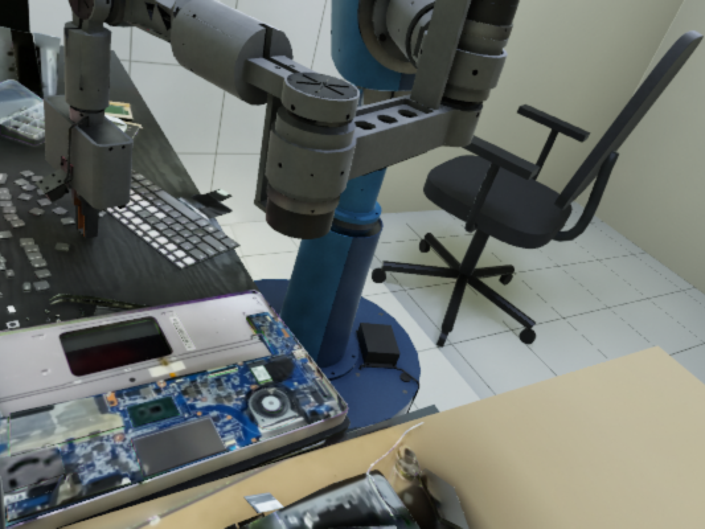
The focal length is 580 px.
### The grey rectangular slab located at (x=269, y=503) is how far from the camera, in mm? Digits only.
470

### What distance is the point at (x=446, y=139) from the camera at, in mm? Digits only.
673

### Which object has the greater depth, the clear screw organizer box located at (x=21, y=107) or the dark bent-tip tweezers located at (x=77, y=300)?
clear screw organizer box

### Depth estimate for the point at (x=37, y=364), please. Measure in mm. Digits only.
566

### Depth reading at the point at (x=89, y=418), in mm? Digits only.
520

